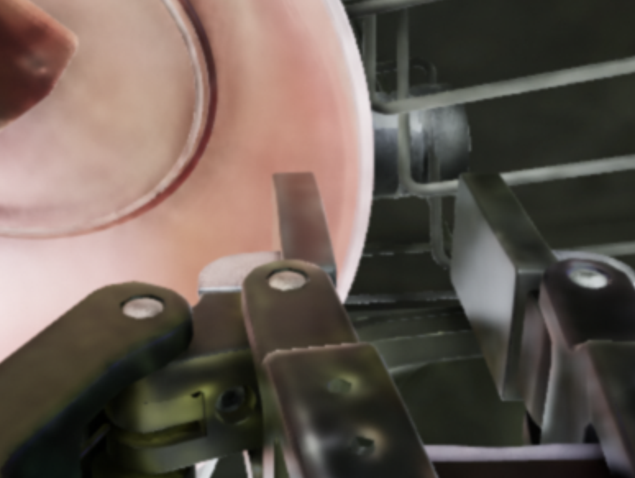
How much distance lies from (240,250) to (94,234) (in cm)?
3.4

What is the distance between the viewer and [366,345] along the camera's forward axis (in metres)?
0.101

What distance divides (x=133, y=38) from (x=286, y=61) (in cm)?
3.4

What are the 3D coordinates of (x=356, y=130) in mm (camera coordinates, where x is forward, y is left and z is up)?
(161, -7, 19)

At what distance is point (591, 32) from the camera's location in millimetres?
285

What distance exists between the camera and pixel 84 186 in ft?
0.653

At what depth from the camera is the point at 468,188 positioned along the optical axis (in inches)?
6.30

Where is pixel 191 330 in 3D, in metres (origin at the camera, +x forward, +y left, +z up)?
(0.116, 0.015, -0.011)

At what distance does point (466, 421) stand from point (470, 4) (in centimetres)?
13.1

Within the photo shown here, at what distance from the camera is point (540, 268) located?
0.134m

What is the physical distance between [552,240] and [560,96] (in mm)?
64

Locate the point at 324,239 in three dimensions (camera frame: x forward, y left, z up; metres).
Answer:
(0.138, -0.001, 0.000)

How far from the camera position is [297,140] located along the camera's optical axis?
0.573 feet

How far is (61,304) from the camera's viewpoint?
203 mm

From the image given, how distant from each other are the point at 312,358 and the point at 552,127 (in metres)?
0.237

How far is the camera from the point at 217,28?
171 mm

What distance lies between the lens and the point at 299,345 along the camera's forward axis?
0.108 meters
